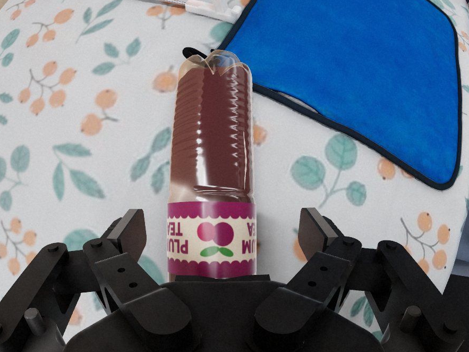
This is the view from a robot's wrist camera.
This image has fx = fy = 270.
For the TCP to aim directly at the blue cloth at x=351, y=72, the required in-plane correction is 13.3 cm to the right and 10.2 cm up.
The TCP must translate sideways to align with point x=184, y=16, by 4.1 cm to the left.
To aim the arm at the wire rack at x=229, y=14, jog it 0.8 cm to the right and 15.9 cm up.
Centering the tool tip on the drink bottle at x=215, y=142 calls for a sideways translation of 0.4 cm to the left.
For the fingers to point right at point x=184, y=16, the wrist-cam view says move up.
